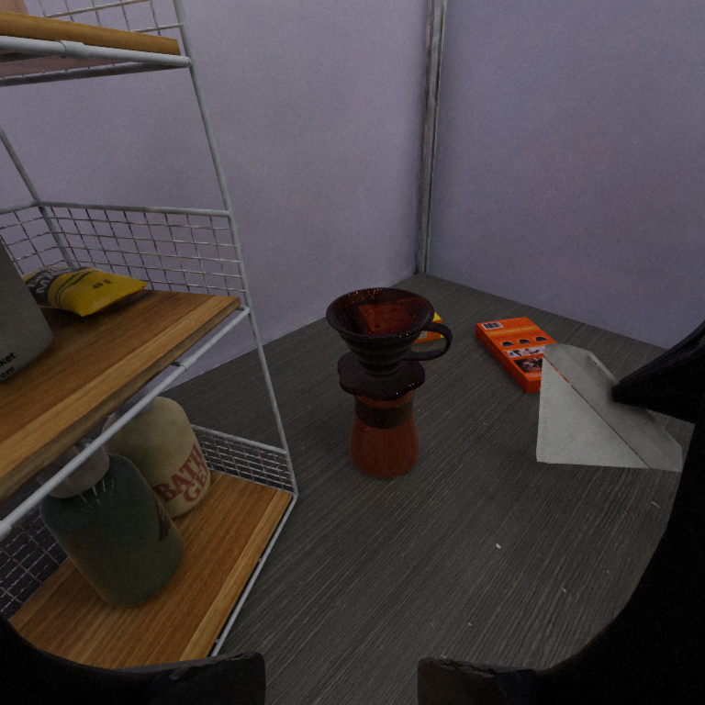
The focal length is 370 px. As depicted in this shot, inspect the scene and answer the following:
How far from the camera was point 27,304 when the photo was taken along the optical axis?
22.6 cm

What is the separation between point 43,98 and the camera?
0.414m

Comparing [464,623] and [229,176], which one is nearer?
[464,623]

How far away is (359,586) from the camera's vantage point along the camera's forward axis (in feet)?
1.145

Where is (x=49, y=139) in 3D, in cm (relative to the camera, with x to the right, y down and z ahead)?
(-35.2, -24.8, 42.9)

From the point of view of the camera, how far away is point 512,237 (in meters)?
0.805

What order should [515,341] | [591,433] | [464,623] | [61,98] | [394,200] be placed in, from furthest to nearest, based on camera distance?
[394,200] → [515,341] → [61,98] → [591,433] → [464,623]

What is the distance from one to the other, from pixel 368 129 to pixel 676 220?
0.562 meters

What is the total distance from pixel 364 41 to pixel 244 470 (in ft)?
2.443

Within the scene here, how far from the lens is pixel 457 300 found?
2.705 feet

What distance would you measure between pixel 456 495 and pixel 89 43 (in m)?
0.461

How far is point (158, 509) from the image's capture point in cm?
32.7

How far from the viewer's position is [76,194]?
0.465 metres

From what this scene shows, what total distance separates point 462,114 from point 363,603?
2.871 feet

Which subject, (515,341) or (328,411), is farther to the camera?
(515,341)

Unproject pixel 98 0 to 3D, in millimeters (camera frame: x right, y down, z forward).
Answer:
(-284, -394, 415)

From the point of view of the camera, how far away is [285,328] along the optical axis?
784 millimetres
